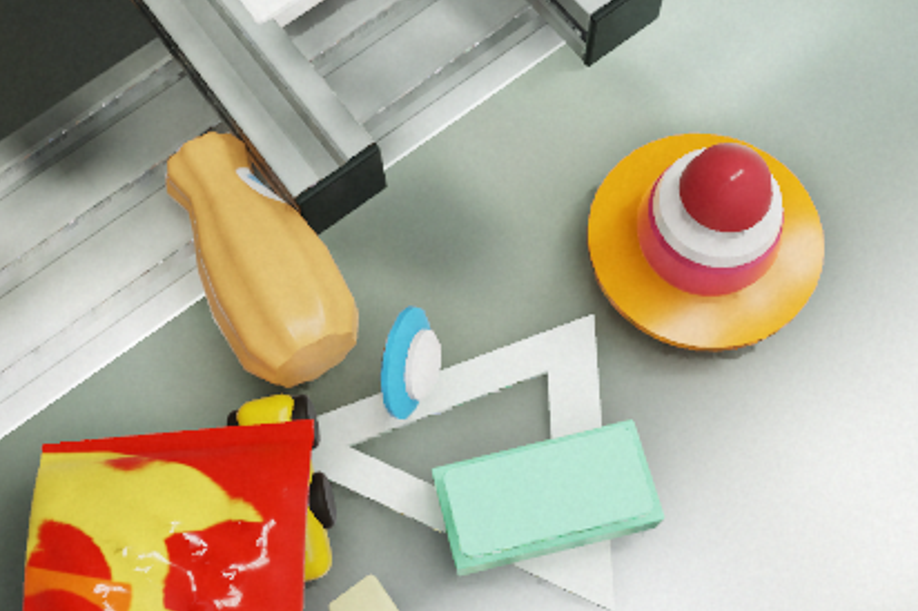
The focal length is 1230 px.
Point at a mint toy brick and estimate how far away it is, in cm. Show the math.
Pixel: (551, 485)
Edge pixels: (445, 523), (650, 471)
Size in the image = sqrt((650 - 445)**2 + (523 - 471)**2) = 211 px
Real size ~ 5.6 cm
Depth = focal length * real size / size in the image = 1230 * 5.6 / 211 = 32.6 cm
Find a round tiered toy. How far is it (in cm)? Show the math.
Pixel: (705, 221)
Edge pixels: (588, 243), (824, 243)
Size in the image = 824 - 588 = 236 px
Real size ~ 6.6 cm
Depth = focal length * real size / size in the image = 1230 * 6.6 / 236 = 34.4 cm
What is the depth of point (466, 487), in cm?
32.5
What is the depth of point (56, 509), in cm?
32.1
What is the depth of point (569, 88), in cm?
39.5
